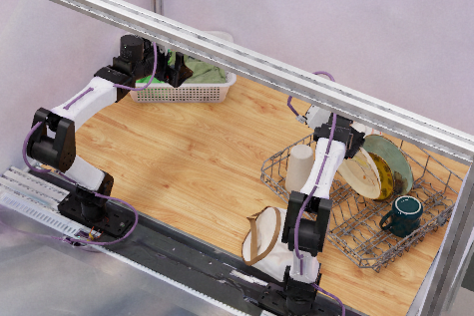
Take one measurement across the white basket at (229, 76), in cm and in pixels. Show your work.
Physical size ≈ 31.3 cm
Edge pixels: (135, 102), (233, 84)
Size in the image = sqrt((233 - 135)^2 + (102 - 84)^2) = 100 px
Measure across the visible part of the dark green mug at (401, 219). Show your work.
Physical size ≈ 11.5 cm
Edge pixels: (394, 235), (413, 197)
Size in the image = sqrt((413 - 394)^2 + (235 - 197)^2) = 42 px
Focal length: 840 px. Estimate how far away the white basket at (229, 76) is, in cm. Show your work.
Depth = focal length * physical size / size in the image = 840 * 31.3 / 100 = 262.9 cm
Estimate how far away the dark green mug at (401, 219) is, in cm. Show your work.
Depth = focal length * physical size / size in the image = 840 * 11.5 / 42 = 230.0 cm
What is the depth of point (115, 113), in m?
2.551
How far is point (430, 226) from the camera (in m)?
2.273
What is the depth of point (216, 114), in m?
2.587
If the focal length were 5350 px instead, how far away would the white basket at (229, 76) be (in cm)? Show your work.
Depth = focal length * physical size / size in the image = 5350 * 31.3 / 100 = 1674.5 cm
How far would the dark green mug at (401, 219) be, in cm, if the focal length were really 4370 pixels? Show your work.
Depth = focal length * physical size / size in the image = 4370 * 11.5 / 42 = 1196.5 cm
